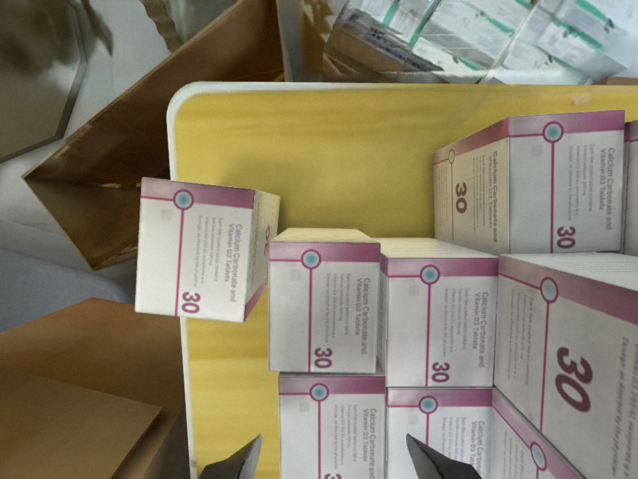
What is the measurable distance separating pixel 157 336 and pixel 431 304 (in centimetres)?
39.8

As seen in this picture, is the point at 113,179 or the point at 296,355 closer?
the point at 296,355

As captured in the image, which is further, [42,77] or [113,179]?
[42,77]

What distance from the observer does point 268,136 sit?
0.764 ft

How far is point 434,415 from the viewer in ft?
0.505

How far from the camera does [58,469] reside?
0.213m

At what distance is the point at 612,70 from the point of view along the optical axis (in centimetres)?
44.9

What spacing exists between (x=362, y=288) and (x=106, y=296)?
0.649 m

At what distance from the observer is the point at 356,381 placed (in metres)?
0.152

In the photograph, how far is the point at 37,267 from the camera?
62.3 centimetres

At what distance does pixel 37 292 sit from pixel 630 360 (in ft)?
2.721

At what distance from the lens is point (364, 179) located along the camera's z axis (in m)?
0.236

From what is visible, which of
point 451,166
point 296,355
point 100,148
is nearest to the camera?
point 296,355

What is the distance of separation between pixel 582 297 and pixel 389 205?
14.7cm

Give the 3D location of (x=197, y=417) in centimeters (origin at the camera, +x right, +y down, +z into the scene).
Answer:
(-9.5, 13.9, 25.4)

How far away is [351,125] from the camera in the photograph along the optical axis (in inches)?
9.14

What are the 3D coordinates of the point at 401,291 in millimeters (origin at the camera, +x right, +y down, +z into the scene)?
(38, 24, 148)

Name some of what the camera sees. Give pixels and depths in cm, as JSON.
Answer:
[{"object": "medicine box", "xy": [202, 237], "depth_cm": 14.6}]
